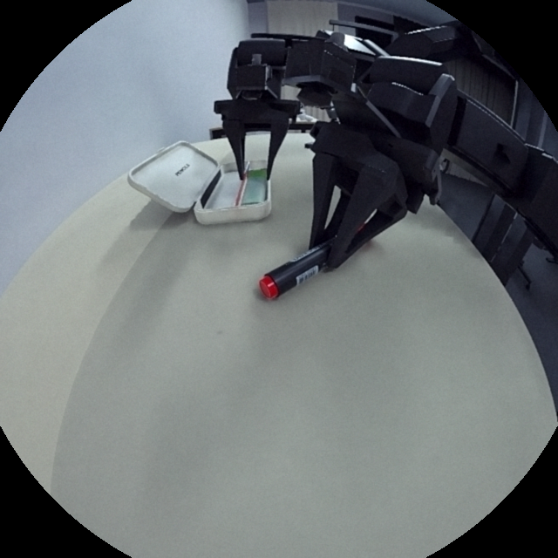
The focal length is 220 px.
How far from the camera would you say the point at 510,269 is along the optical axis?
1.126 feet

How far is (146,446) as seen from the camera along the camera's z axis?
0.258ft

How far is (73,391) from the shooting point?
0.093 m

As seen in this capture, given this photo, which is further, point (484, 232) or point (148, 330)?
point (484, 232)

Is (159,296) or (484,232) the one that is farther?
(484,232)

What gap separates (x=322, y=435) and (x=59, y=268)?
0.366 metres

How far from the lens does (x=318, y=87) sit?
0.238 feet

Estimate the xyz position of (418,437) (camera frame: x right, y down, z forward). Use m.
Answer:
(0.075, 0.086, 0.078)

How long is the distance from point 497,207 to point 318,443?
67.1 cm

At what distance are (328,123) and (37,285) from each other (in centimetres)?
41.5

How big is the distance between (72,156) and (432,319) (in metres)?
0.832

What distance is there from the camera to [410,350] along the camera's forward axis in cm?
11.7

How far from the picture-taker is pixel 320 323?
0.136m

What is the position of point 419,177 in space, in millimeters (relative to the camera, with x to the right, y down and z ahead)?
(102, -74, 122)

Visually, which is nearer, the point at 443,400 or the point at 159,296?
the point at 443,400

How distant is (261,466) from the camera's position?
78mm

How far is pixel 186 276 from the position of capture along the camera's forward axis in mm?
172
